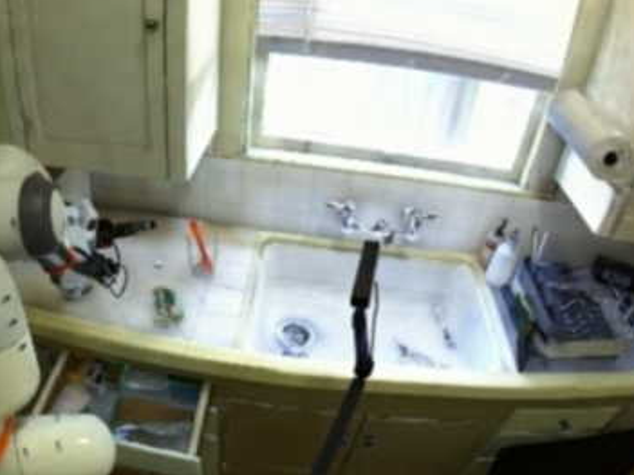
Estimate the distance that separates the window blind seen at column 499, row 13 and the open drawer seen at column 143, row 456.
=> 1.44 metres.
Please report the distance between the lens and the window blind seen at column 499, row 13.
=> 1.13 metres.
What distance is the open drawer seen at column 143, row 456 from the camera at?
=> 1.01 metres.
